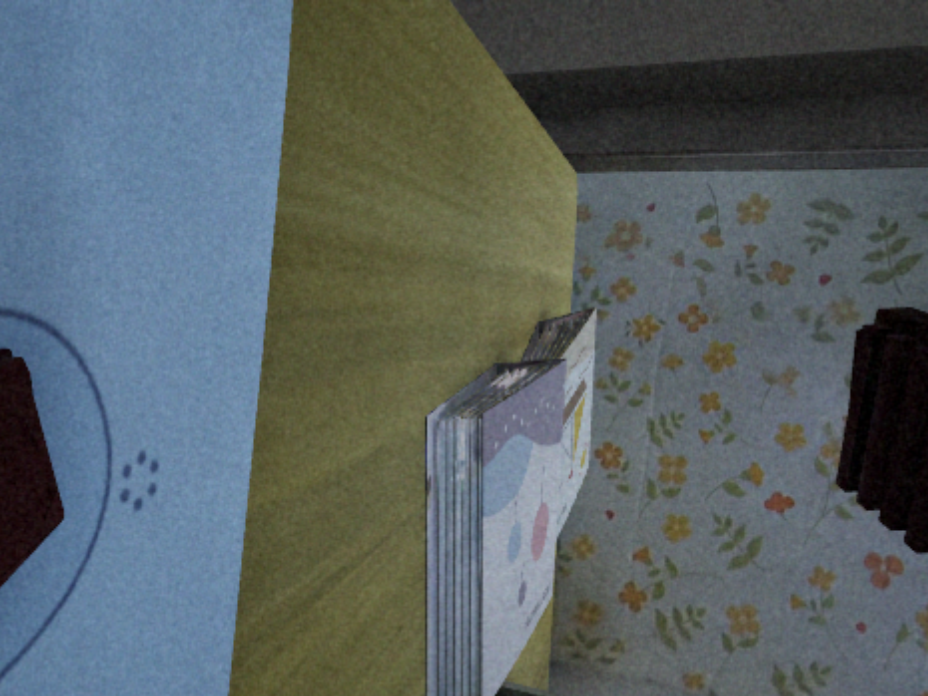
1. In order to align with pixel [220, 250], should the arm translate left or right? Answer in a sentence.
For alignment with pixel [220, 250], the direction of travel is left.
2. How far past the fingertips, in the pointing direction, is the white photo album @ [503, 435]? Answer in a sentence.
Measured along the approach axis, the fingertips are short of the white photo album @ [503, 435] by 24.6 cm.
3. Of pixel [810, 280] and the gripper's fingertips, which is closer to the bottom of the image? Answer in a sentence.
The gripper's fingertips are closer to the bottom edge than pixel [810, 280].
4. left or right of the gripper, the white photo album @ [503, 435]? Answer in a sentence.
To reach the white photo album @ [503, 435], the hand has to go right.
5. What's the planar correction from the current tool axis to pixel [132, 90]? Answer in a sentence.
To center pixel [132, 90] on the tool axis, the gripper moves 5.0 cm to the left and 3.8 cm up.
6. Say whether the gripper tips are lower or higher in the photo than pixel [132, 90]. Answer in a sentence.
The gripper tips are lower in the photo.
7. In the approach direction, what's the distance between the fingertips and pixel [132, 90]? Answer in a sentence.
In the pointing direction, the distance still to close between the jaws and pixel [132, 90] is 4.6 cm.
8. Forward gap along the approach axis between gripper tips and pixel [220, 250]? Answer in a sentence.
Ignoring sideways offset, pixel [220, 250] is ahead of the fingertips along the approach axis by 6.1 cm.
